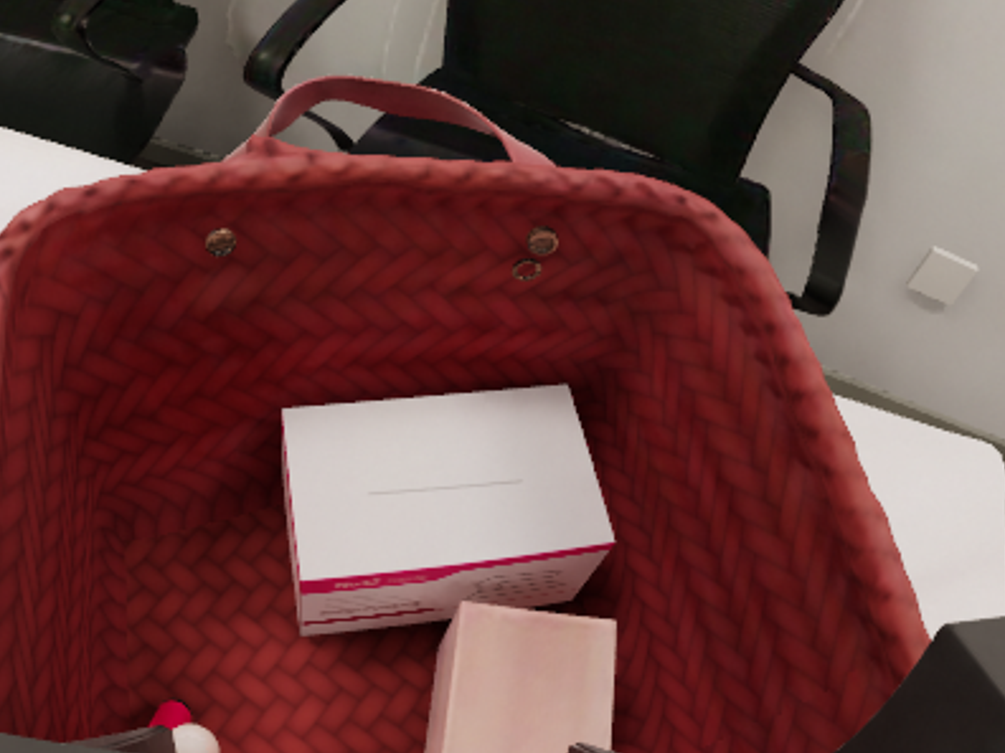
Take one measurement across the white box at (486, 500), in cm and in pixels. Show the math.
Actual span ≈ 12.4 cm
Edge pixels: (286, 523), (598, 488)
Span in the image = sqrt((598 - 286)^2 + (523 - 488)^2) = 314 px
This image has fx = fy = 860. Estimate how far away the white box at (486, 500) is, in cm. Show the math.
Distance = focal length * actual span / span in the image = 860 * 12.4 / 314 = 34.0 cm
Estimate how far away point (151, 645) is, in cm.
34.1
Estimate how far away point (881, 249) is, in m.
1.158
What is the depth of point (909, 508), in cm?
42.7
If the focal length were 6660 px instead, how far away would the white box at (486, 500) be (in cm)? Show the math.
Distance = focal length * actual span / span in the image = 6660 * 12.4 / 314 = 263.0 cm
